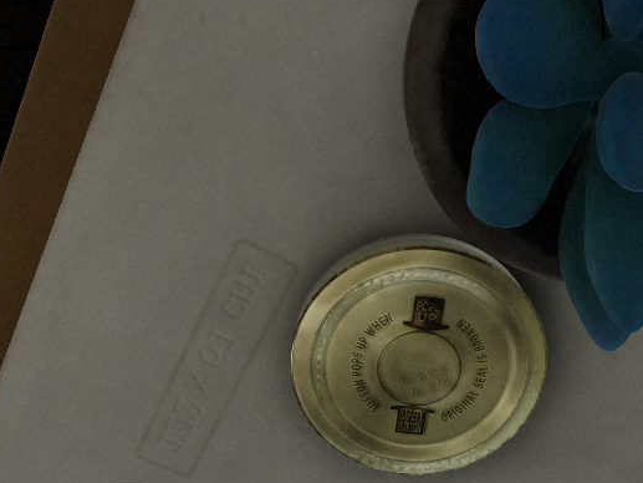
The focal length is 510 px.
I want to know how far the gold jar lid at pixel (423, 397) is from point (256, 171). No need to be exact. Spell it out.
Seven centimetres
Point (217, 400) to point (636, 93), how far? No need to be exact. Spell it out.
Thirteen centimetres
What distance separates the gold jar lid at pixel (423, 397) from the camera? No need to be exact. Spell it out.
Thirteen centimetres
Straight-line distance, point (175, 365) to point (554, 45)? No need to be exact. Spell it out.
Thirteen centimetres
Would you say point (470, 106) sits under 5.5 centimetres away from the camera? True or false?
False
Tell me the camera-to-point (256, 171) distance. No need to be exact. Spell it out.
Thirteen centimetres
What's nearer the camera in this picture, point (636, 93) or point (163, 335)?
Point (636, 93)
